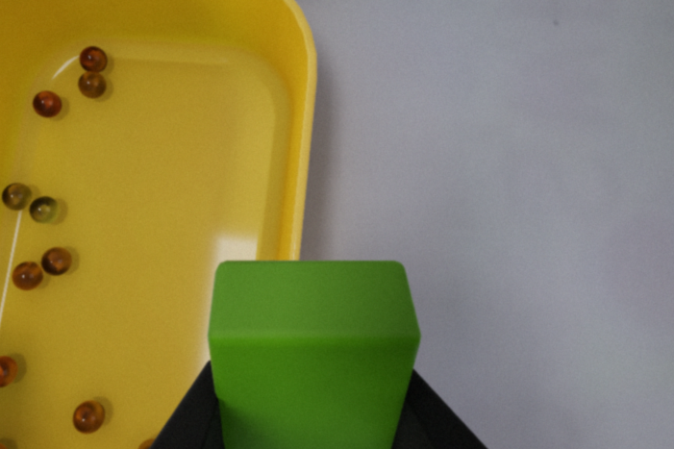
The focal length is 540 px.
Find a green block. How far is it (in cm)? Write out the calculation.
Pixel: (323, 423)
Edge pixels: (214, 385), (408, 385)
Apparent size = 408 - 214 = 194 px
Physical size ≈ 2.8 cm
Depth = focal length × physical size / apparent size = 540 × 2.8 / 194 = 7.8 cm
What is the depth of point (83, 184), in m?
0.255
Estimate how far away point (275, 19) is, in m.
0.218
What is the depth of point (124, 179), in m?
0.253
